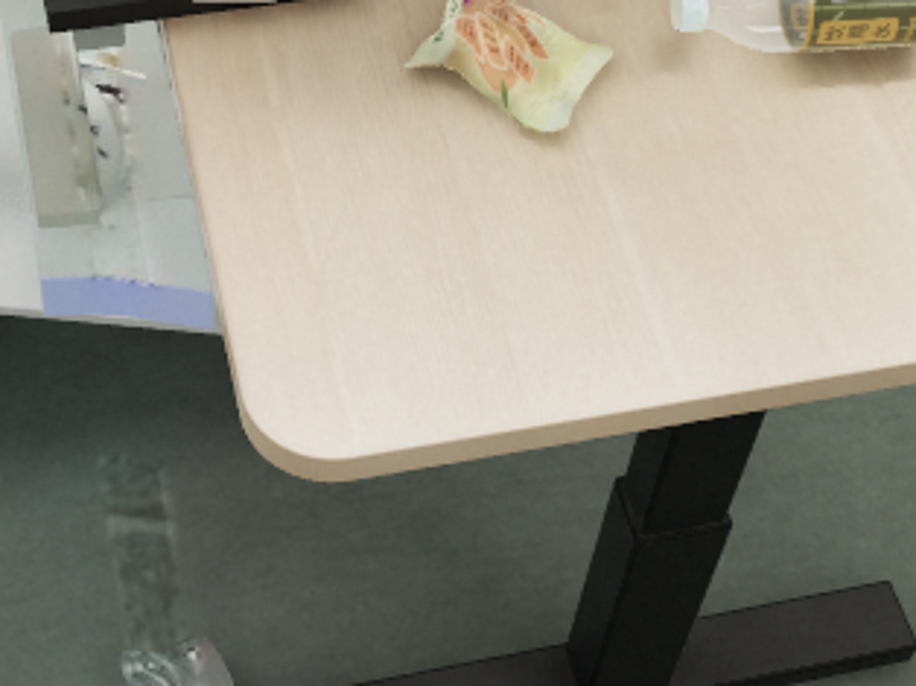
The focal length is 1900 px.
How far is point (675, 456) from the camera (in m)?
1.357
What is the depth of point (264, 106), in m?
1.188
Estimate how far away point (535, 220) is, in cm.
114.5
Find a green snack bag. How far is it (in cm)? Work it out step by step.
Location: (535, 83)
Edges: (443, 16), (577, 100)
Size in pixels = sqrt((577 - 443)^2 + (100 - 16)^2) = 158 px
Physical size: about 10.4 cm
Depth = focal length * physical size / size in pixels = 1900 * 10.4 / 158 = 125.1 cm
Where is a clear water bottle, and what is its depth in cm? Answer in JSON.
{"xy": [856, 18], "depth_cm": 121.7}
